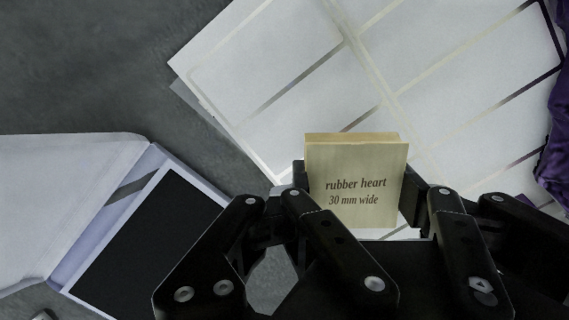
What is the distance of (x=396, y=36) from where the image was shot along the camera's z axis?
0.609ft

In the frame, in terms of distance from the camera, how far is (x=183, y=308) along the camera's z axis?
6.9 cm

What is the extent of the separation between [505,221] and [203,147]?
190 millimetres

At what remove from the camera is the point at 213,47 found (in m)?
0.190

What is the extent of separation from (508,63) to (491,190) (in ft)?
0.320

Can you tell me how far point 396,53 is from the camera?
19.0 centimetres

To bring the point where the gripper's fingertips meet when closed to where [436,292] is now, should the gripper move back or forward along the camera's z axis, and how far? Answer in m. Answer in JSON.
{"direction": "back", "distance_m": 0.095}

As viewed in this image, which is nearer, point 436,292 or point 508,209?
point 436,292

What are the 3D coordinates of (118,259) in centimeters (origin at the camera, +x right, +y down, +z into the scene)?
(-14.9, 8.9, 25.5)

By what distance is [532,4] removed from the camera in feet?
0.583

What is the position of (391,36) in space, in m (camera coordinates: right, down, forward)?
(0.070, -0.081, 0.186)

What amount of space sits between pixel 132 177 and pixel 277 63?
0.149 m

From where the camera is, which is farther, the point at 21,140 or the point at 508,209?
the point at 21,140

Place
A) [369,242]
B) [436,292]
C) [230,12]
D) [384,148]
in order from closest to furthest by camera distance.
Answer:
[436,292], [369,242], [384,148], [230,12]

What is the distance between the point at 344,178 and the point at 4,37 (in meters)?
0.245

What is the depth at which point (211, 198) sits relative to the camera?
231 mm

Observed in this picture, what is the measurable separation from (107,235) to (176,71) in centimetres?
15.7

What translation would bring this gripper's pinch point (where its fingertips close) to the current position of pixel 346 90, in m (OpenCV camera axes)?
(0.007, -0.056, 0.030)

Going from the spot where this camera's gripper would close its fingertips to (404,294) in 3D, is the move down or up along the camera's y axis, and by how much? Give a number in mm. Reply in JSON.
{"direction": "down", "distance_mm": 28}

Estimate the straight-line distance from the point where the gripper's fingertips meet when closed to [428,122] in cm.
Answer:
8.6

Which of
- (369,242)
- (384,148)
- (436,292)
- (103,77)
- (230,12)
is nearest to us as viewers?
(436,292)

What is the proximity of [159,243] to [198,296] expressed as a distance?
0.654 ft

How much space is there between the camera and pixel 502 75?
194 mm

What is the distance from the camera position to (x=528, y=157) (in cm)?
21.6

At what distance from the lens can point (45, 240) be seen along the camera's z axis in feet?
0.772

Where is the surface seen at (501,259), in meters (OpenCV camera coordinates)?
(0.087, 0.040, 0.114)

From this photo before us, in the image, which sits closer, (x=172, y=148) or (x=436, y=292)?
(x=436, y=292)
